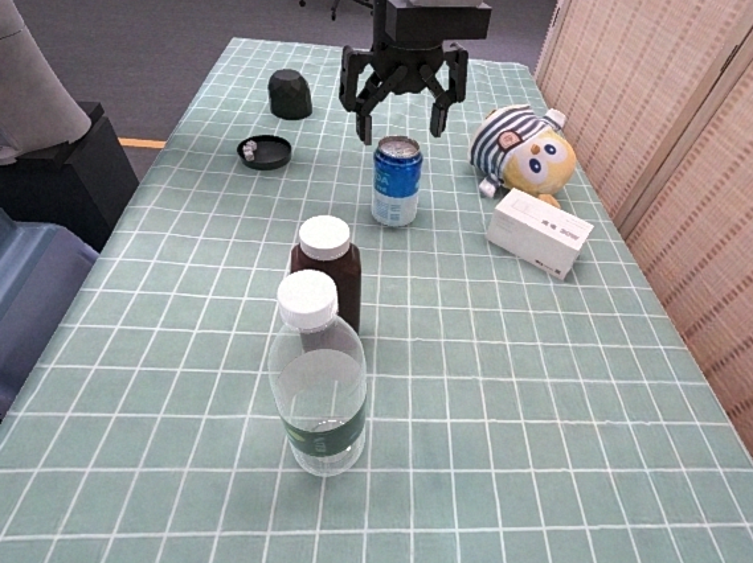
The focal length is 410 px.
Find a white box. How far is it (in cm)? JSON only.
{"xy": [556, 242], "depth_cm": 52.8}
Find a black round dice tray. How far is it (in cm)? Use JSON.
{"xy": [279, 151], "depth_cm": 67.3}
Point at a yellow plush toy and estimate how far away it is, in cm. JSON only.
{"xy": [544, 163], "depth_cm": 60.7}
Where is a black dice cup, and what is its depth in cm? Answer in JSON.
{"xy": [283, 83], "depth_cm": 71.0}
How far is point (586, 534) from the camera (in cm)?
35.6
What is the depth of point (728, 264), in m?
0.616
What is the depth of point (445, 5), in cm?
34.0
